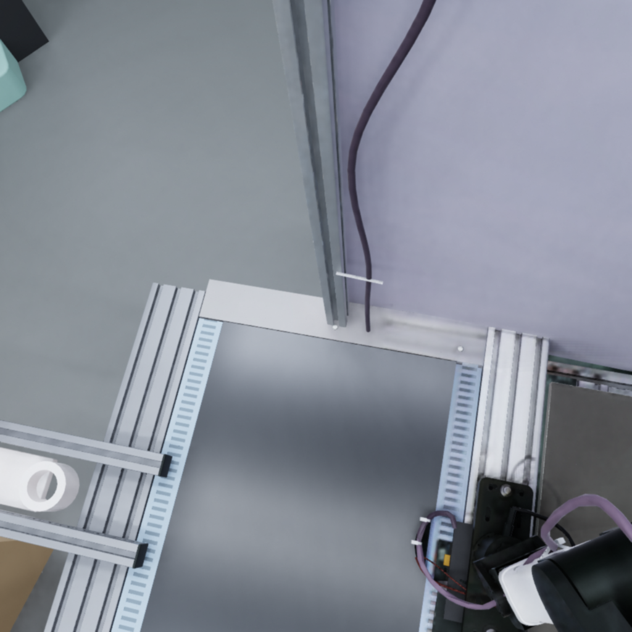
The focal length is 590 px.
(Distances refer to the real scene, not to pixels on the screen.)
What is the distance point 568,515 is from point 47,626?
71.7 centimetres

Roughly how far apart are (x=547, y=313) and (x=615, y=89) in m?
0.430

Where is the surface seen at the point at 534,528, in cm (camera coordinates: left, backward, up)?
(-29.6, -79.8, -28.7)

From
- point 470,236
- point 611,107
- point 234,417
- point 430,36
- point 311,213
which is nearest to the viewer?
point 430,36

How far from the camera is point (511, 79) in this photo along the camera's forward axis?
40.7 cm

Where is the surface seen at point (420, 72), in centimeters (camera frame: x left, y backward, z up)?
(-7.4, -41.9, 17.3)

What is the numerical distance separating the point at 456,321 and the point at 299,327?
0.777ft

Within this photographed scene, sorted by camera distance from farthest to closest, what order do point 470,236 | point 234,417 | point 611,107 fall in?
point 234,417
point 470,236
point 611,107

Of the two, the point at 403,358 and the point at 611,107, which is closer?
the point at 611,107

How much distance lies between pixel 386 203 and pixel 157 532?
55.7cm

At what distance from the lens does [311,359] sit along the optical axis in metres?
0.885

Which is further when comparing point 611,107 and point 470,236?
point 470,236

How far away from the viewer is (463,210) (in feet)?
1.918

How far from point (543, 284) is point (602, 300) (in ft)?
0.243

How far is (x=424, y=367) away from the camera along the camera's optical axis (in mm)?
867

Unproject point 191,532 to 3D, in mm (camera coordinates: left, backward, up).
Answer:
(173, -820, -302)

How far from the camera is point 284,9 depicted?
13.30 inches

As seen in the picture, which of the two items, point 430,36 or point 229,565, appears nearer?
point 430,36

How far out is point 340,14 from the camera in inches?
15.18

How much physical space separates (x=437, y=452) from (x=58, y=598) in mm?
559

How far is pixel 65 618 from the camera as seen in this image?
79.8 cm

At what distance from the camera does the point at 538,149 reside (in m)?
0.471

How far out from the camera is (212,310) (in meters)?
0.924
